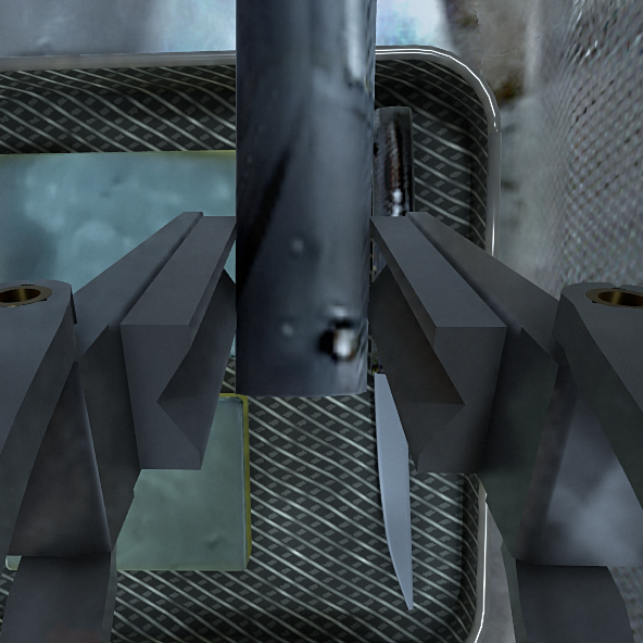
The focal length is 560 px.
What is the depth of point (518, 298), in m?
0.065
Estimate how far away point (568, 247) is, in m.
0.210
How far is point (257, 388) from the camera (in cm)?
10.9
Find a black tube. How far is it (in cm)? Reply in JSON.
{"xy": [293, 47], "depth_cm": 10.2}
